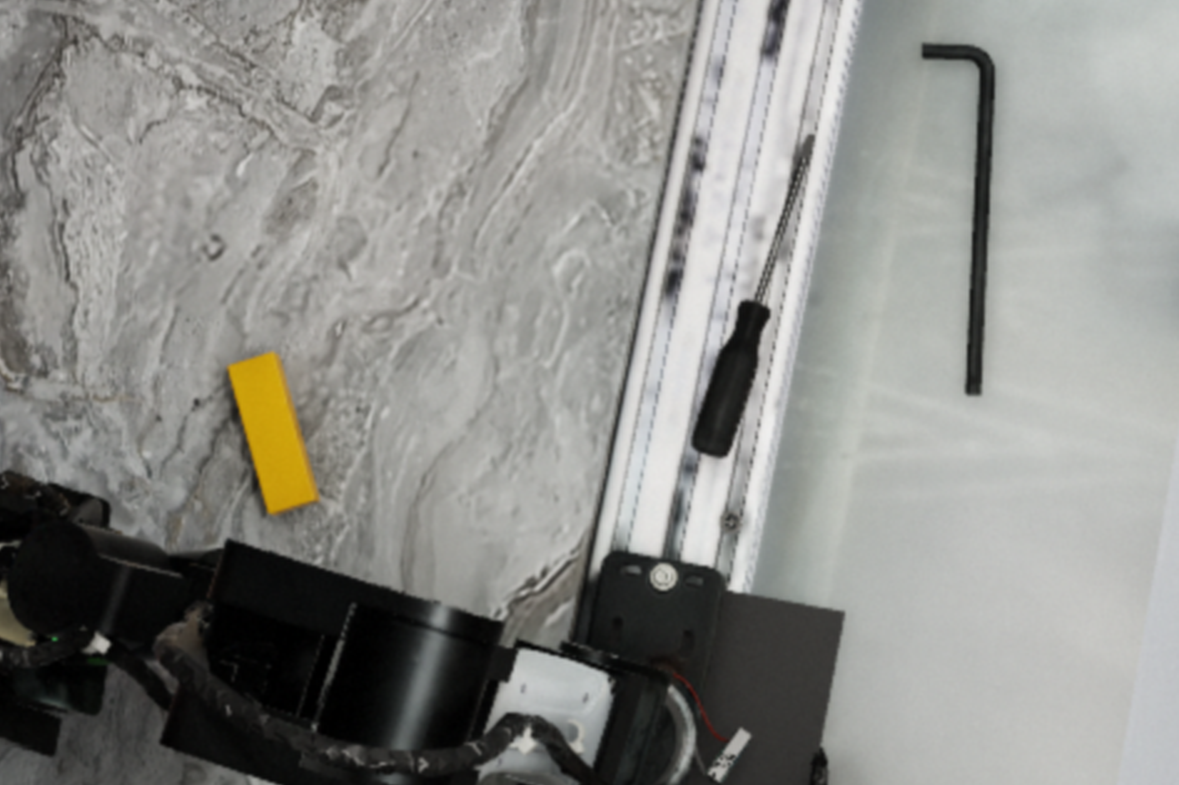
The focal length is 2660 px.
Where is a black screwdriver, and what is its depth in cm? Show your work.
Location: (731, 365)
Edge pixels: (706, 455), (813, 135)
Apparent size = √((813 - 706)² + (455 - 135)²) = 337 px
Actual size ≈ 19.3 cm
Distance from the camera = focal length × actual size / apparent size = 2660 × 19.3 / 337 = 152.3 cm
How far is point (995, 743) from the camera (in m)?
1.483
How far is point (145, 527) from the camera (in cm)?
151.3
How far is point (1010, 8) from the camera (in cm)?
153.4
